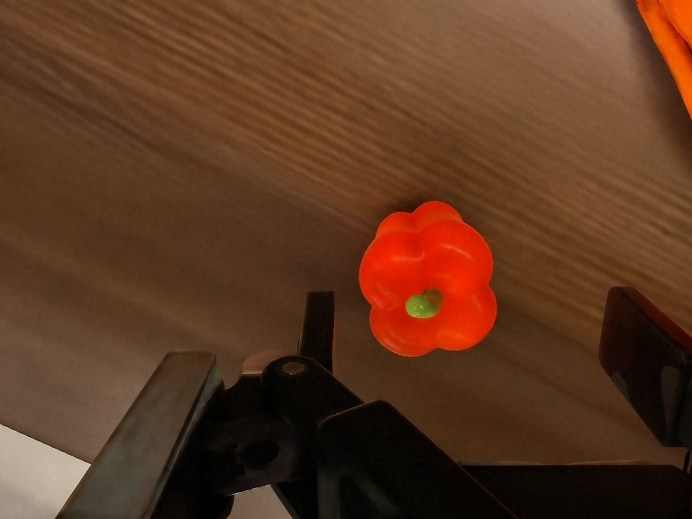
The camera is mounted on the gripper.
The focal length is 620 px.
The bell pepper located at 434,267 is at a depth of 21 centimeters.
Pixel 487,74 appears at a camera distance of 24 centimeters.
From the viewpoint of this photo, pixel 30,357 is 28 centimeters away.
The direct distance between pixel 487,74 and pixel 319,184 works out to 8 centimeters.
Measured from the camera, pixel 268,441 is 10 centimeters away.
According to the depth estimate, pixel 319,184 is 25 centimeters from the camera.
